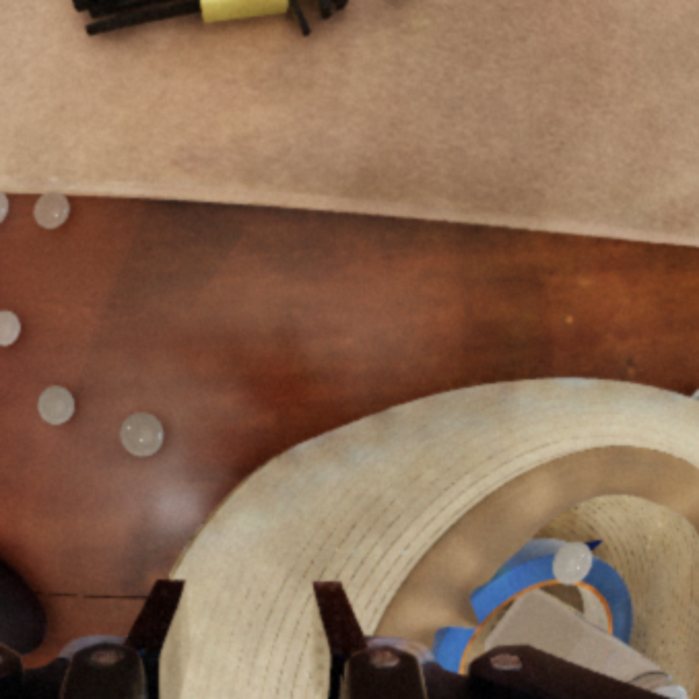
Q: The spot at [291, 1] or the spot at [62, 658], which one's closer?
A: spot at [62, 658]
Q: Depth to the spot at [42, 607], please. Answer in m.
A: 0.247
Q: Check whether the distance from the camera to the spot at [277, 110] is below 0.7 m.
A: Yep
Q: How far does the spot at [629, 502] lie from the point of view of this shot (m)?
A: 0.261
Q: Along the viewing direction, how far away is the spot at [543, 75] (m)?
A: 0.299
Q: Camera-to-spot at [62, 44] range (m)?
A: 0.261
